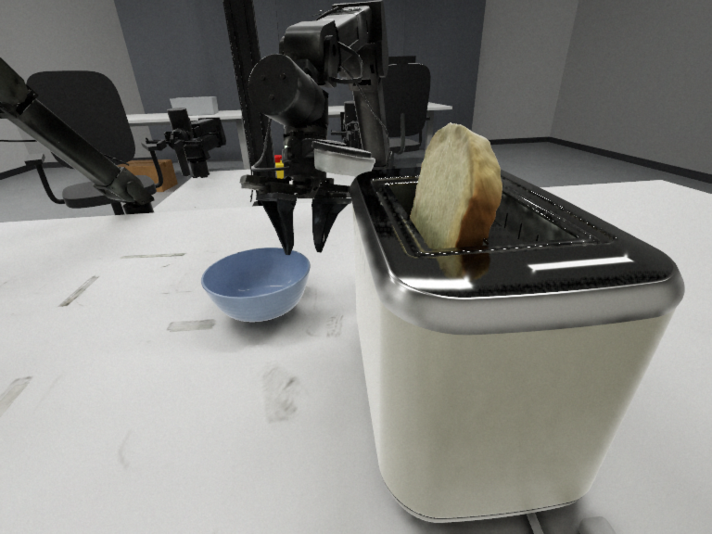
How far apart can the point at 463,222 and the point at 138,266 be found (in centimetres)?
58.0

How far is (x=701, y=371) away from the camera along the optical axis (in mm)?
351

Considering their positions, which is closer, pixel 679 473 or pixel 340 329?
pixel 679 473

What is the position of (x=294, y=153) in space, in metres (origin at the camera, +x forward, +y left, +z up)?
(0.429, 0.075, 0.138)

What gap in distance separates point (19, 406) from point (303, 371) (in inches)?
10.64

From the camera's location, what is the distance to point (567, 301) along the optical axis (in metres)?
0.151

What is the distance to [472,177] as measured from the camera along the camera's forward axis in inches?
7.78

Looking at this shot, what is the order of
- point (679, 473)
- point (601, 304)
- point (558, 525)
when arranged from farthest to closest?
point (679, 473) → point (558, 525) → point (601, 304)

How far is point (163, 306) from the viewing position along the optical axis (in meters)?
0.484

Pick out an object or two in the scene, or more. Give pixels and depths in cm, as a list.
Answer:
- blue bowl [245, 286]: 49.7 cm
- cream toaster [474, 400]: 17.1 cm

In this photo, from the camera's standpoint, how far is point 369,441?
294 mm

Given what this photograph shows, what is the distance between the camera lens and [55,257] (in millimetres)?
637

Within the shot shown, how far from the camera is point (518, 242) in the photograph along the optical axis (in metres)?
0.200

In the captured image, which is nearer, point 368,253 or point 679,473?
point 368,253

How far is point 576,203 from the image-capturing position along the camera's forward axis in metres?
0.809

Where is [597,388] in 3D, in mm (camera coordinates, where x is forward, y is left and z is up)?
(174, -119, -60)

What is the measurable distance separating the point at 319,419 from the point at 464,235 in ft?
0.697

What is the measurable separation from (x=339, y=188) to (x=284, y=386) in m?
0.278
